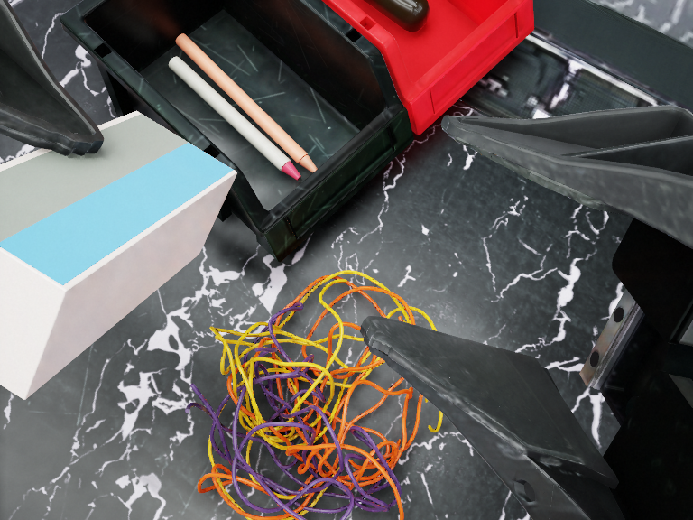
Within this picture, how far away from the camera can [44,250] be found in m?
0.226

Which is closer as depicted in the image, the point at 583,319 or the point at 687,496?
the point at 687,496

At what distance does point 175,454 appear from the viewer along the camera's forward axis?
1.463 feet

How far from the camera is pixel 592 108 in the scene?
548 mm

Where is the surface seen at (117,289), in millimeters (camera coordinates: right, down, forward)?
(-76, 10, 261)

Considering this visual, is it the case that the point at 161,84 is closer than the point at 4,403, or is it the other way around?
the point at 4,403

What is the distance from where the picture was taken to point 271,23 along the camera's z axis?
51.2cm

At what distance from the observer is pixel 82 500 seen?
17.09 inches

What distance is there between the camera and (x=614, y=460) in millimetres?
258

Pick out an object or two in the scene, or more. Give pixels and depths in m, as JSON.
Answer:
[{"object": "orange cable", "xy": [379, 403], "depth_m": 0.456}, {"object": "light orange writing utensil", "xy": [277, 137], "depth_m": 0.508}, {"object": "yellow cable", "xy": [224, 342], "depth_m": 0.404}, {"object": "purple cable", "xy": [277, 462], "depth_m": 0.441}]

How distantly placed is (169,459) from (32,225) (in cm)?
24.5

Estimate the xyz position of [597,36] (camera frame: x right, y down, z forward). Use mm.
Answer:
(181, -161, 567)

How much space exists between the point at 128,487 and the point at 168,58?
27.9cm

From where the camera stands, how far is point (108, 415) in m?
0.451

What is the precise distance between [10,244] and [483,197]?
349 mm

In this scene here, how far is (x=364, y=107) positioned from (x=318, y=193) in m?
0.074

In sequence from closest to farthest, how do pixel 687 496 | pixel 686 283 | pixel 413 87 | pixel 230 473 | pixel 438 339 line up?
pixel 687 496 → pixel 686 283 → pixel 438 339 → pixel 230 473 → pixel 413 87

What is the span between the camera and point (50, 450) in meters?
0.442
